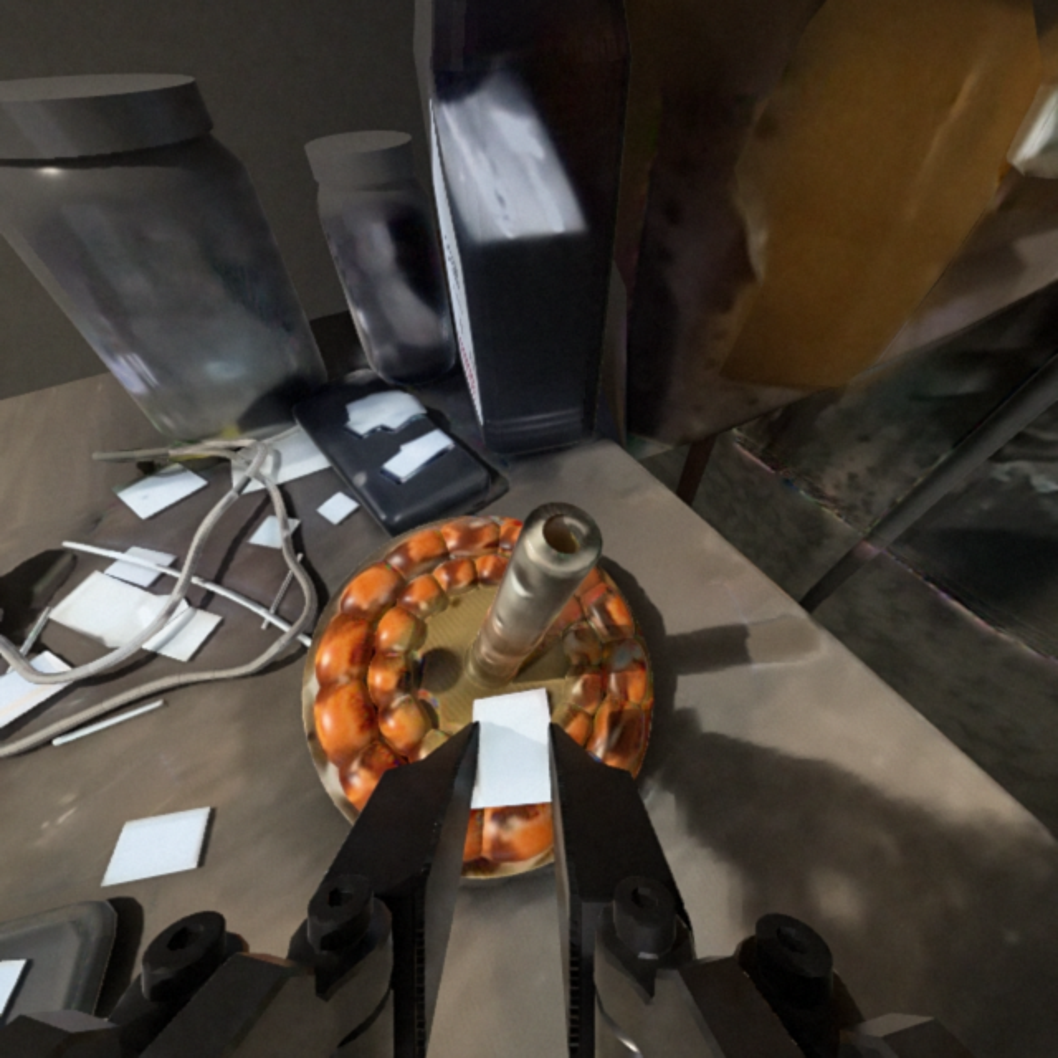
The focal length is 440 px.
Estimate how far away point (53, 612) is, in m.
0.220
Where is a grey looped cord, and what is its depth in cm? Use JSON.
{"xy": [192, 562], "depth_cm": 22.2}
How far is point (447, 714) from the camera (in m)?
0.154
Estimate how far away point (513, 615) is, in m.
0.106
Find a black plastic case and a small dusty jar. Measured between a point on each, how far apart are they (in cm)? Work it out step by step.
Black plastic case: at (425, 496), depth ≈ 24.1 cm
Small dusty jar: at (387, 314), depth ≈ 29.4 cm
Gap across the image ≈ 13.0 cm
Depth gap = 29.4 − 24.1 = 5.3 cm
Distance = √(gap across the image² + depth gap²) = √(13.0² + 5.3²) = 14.0 cm
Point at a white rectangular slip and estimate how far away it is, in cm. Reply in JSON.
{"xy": [156, 496], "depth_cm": 27.0}
